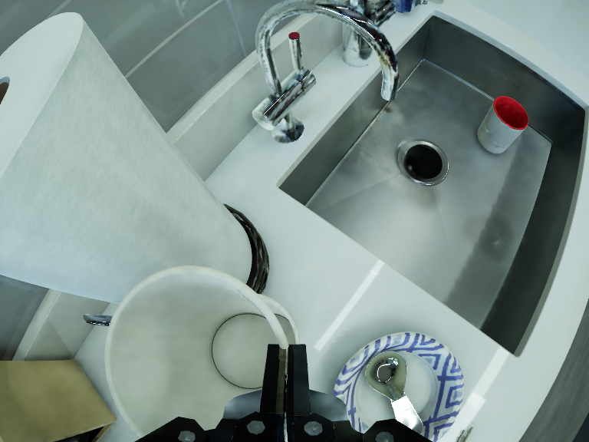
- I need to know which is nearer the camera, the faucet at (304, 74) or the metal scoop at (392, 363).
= metal scoop
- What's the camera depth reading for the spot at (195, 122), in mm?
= 342
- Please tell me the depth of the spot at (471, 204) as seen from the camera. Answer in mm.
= 540
